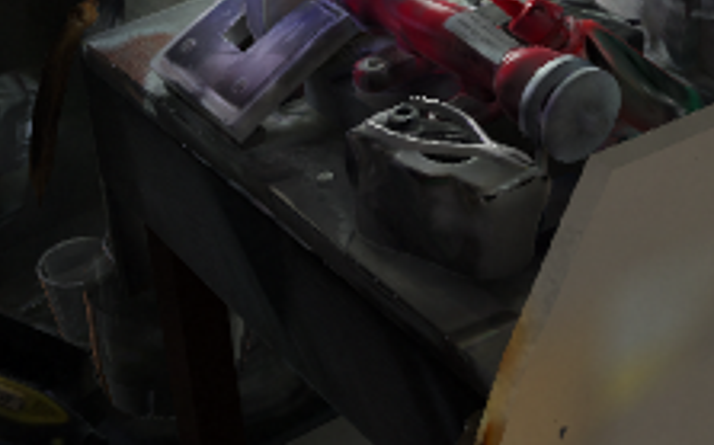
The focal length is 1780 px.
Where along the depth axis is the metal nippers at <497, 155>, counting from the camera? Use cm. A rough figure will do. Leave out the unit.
94
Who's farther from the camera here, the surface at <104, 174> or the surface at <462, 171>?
surface at <104, 174>
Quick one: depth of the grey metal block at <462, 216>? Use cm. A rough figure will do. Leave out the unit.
95
